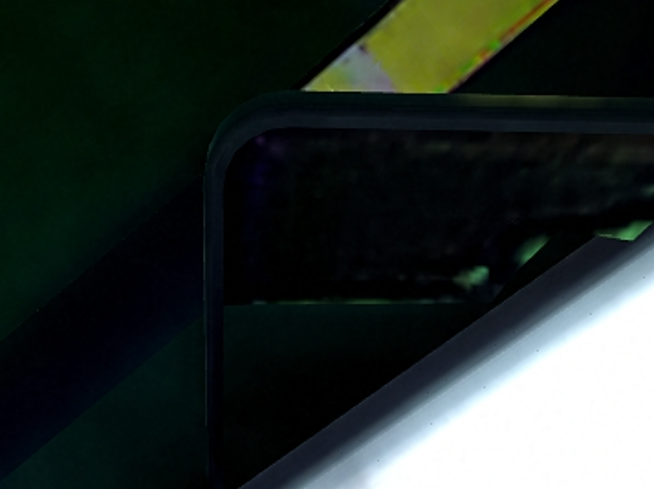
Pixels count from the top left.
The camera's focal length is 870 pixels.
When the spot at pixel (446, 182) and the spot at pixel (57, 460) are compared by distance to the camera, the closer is the spot at pixel (446, 182).
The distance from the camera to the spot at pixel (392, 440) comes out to 11 centimeters.
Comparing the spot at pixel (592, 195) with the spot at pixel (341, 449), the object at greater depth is the spot at pixel (341, 449).
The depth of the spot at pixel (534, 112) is 9 centimeters.
